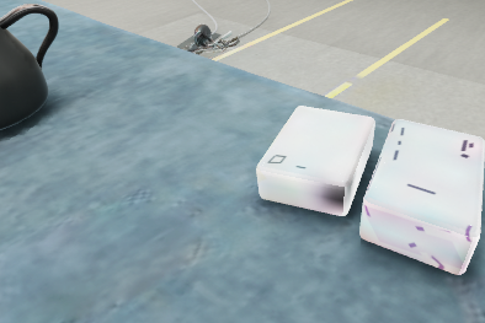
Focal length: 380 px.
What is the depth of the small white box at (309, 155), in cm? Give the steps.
True size ≈ 5.5 cm
Edges: (269, 147), (364, 168)
Size in the image = √((364 - 269)² + (168 - 147)²) = 97 px
Depth = focal length × true size / size in the image = 380 × 5.5 / 97 = 21.5 cm
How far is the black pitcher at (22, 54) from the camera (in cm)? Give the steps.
True size ≈ 8.1 cm
Edges: (22, 5), (22, 121)
Size in the image = 121 - 5 = 116 px
Depth = focal length × true size / size in the image = 380 × 8.1 / 116 = 26.5 cm
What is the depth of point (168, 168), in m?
0.24
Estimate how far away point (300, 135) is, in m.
0.23
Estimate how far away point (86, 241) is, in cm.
19.9
